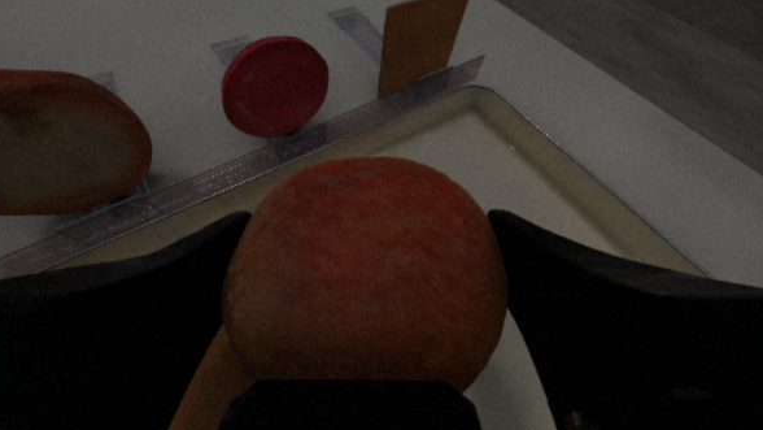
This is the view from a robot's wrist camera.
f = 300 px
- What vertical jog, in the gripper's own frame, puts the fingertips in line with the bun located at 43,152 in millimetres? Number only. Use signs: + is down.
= -20
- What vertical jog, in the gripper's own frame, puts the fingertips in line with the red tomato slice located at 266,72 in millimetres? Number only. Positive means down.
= -60
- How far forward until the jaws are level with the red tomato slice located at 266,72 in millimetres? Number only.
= 100
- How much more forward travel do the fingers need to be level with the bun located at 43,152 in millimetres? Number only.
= 50
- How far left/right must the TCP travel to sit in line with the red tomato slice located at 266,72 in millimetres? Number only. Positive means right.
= -70
